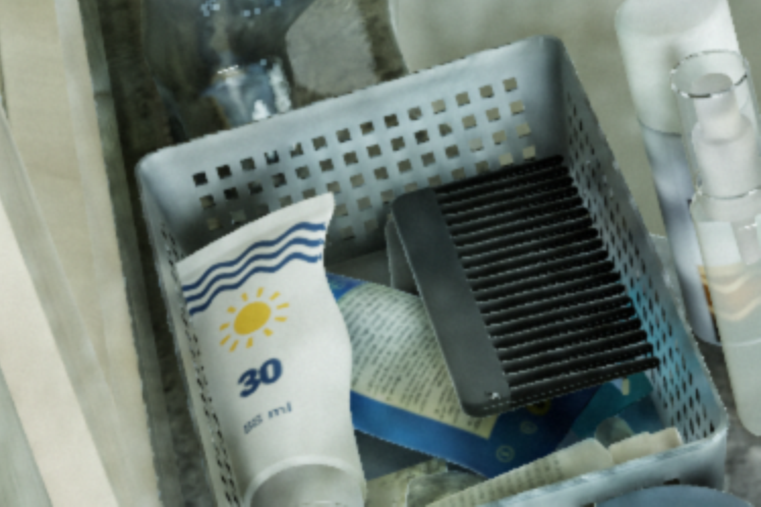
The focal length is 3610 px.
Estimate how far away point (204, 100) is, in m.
1.309
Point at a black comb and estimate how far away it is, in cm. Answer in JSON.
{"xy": [558, 308], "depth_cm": 111.8}
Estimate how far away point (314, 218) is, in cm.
116.3
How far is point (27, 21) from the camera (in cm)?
114.5
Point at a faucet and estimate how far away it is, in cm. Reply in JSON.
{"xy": [218, 76], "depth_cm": 131.1}
